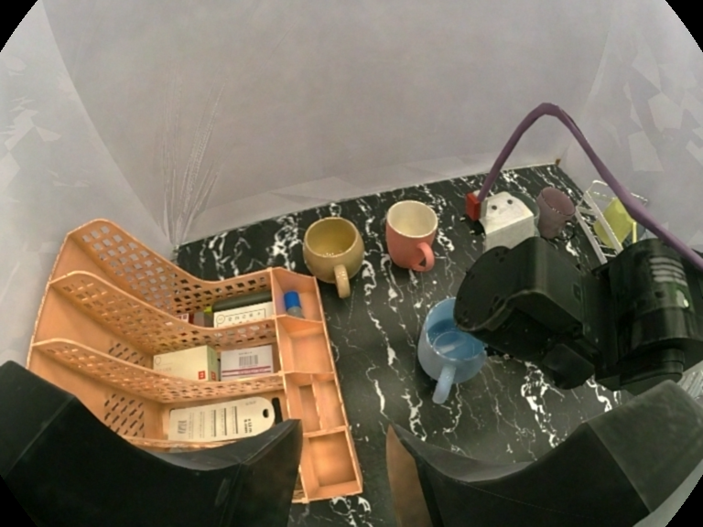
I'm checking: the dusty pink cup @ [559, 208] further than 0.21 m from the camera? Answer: Yes
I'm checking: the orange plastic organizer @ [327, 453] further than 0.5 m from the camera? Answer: No
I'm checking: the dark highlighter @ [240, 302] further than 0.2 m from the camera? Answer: Yes
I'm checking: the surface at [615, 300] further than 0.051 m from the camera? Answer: Yes
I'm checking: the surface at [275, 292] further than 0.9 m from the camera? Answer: No
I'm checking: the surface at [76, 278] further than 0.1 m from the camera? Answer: Yes
